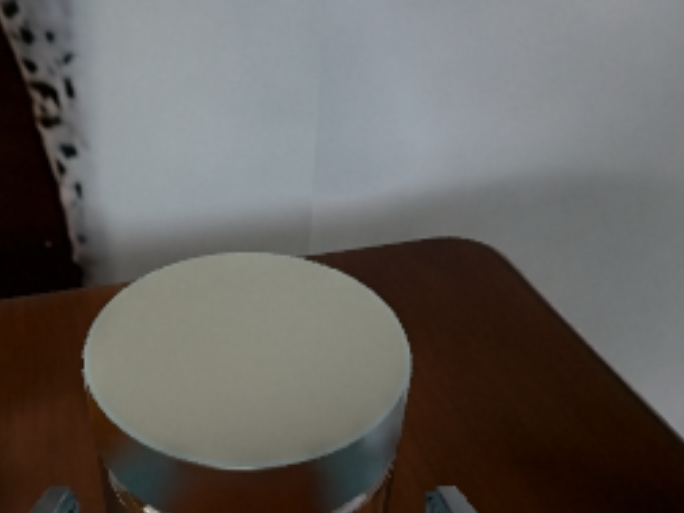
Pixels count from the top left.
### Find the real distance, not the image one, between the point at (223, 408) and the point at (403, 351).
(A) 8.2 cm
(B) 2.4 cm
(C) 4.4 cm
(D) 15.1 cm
(C) 4.4 cm

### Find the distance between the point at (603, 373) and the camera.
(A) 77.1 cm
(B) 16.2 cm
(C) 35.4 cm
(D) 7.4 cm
(C) 35.4 cm

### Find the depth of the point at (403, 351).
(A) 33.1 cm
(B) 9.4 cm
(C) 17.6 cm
(C) 17.6 cm

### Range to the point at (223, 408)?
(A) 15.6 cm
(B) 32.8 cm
(A) 15.6 cm

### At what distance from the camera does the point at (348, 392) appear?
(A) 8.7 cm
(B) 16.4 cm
(B) 16.4 cm

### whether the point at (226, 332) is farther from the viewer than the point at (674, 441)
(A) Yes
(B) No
(B) No

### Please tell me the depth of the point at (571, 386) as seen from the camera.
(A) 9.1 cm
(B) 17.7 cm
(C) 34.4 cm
(C) 34.4 cm

